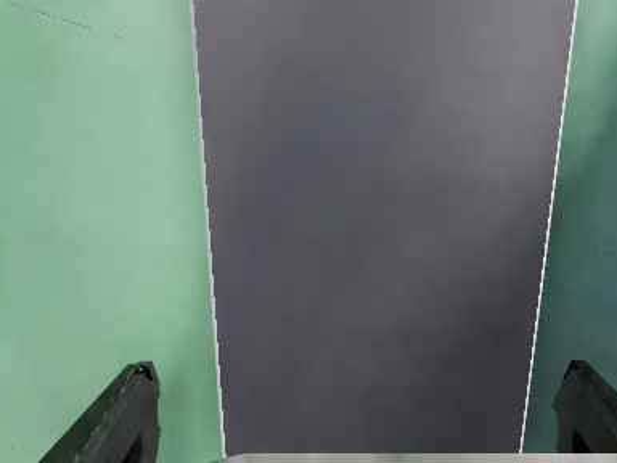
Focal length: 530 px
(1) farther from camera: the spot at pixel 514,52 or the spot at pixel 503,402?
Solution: spot at pixel 503,402
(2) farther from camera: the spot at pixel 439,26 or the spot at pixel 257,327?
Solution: spot at pixel 257,327
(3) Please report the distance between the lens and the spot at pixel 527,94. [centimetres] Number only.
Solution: 12.0
